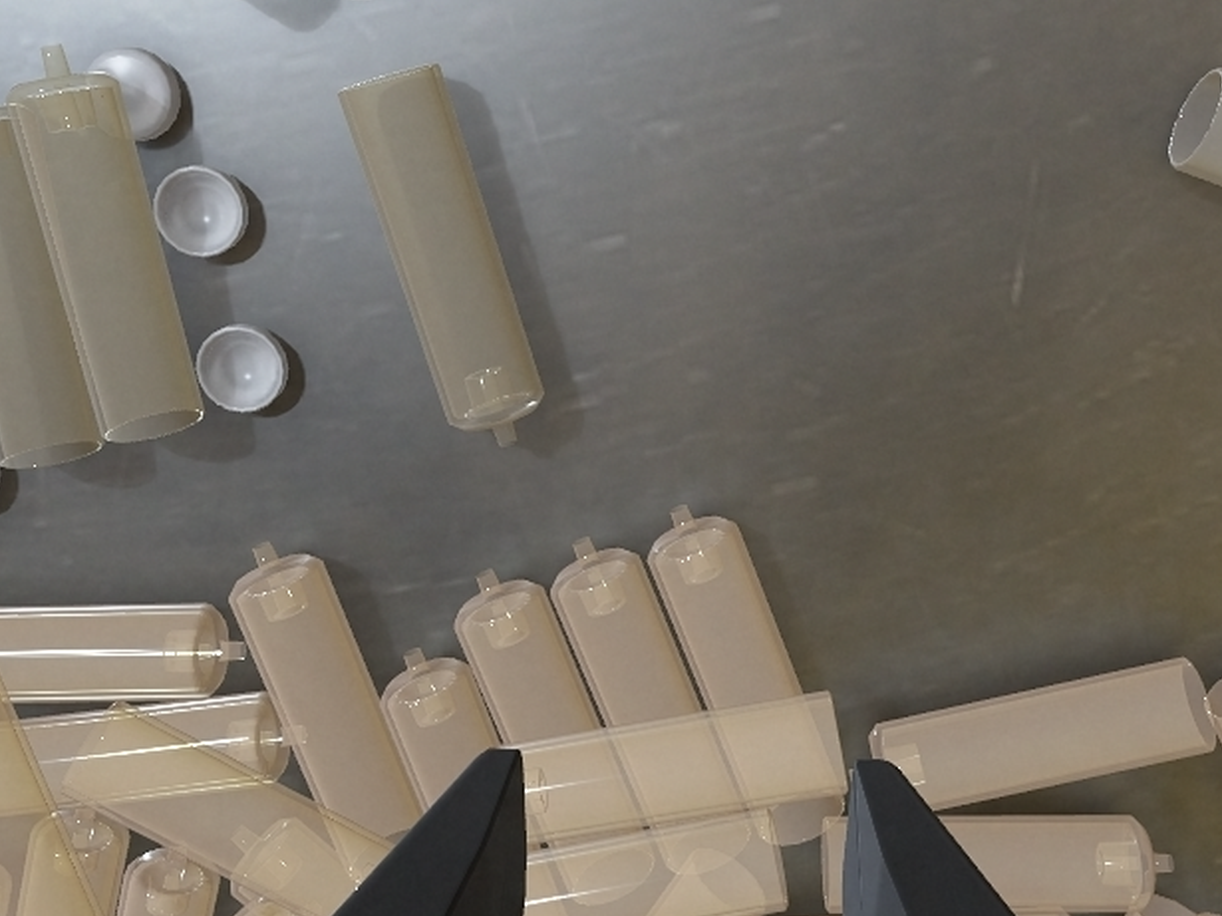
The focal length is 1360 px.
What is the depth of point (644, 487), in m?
0.206
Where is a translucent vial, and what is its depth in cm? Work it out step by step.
Position in the image: (503, 378)
Edge pixels: (387, 75), (506, 446)
Size in the image = √((506 − 387)² + (446 − 75)²) = 390 px
Real size ≈ 5.4 cm
Distance = focal length × real size / size in the image = 1360 × 5.4 / 390 = 18.8 cm
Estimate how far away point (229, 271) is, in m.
0.199
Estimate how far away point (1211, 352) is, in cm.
20.0
